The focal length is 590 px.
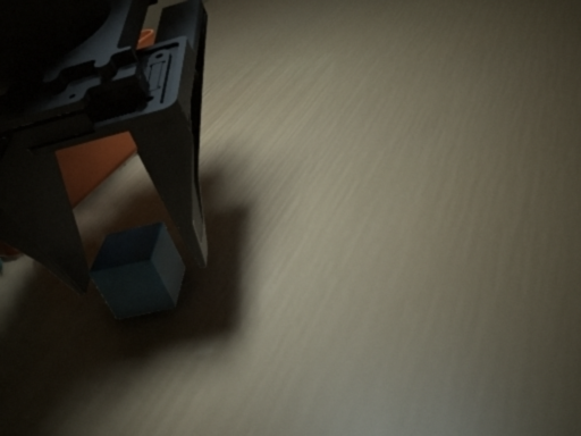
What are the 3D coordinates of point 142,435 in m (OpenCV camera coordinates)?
(-0.054, 0.079, 0.214)

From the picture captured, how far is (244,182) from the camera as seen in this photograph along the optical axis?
35.1cm

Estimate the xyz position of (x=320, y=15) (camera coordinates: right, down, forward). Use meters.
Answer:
(0.031, -0.205, 0.598)

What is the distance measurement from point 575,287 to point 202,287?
0.158 m

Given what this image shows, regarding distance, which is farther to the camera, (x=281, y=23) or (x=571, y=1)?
(x=281, y=23)

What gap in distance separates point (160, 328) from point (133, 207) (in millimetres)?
125

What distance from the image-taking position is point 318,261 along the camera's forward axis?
269 millimetres

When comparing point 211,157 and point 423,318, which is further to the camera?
point 211,157

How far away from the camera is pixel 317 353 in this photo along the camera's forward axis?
223 mm

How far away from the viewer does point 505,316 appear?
0.212 metres

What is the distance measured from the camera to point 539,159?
0.285 m

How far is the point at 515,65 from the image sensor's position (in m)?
0.378

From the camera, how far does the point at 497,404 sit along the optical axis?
184 millimetres

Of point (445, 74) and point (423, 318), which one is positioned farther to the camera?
point (445, 74)

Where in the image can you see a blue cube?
(152, 271)

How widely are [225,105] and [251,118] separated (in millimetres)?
47

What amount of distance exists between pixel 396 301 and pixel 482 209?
6.6 centimetres

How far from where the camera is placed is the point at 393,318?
22.7cm
